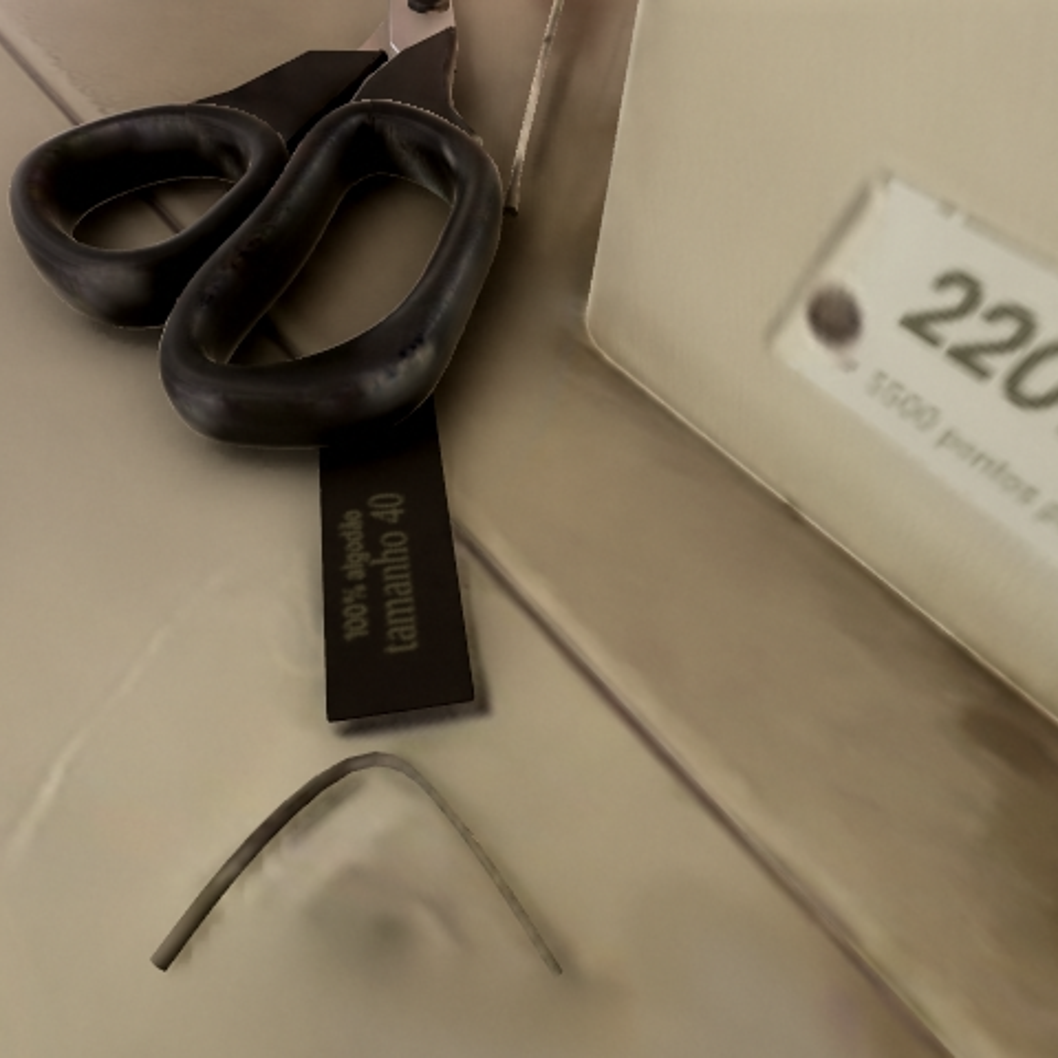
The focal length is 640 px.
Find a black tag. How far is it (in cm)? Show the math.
Pixel: (406, 541)
Endpoints: (322, 566), (453, 547)
Size in pixels = √((453 − 322)² + (566 − 547)²) = 132 px
Actual size ≈ 1.6 cm
Distance from the camera = focal length × actual size / size in pixels = 640 × 1.6 / 132 = 7.8 cm
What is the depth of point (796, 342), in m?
0.074
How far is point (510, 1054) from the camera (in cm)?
5.6
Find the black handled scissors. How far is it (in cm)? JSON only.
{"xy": [276, 120], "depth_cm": 11.2}
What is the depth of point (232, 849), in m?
0.064
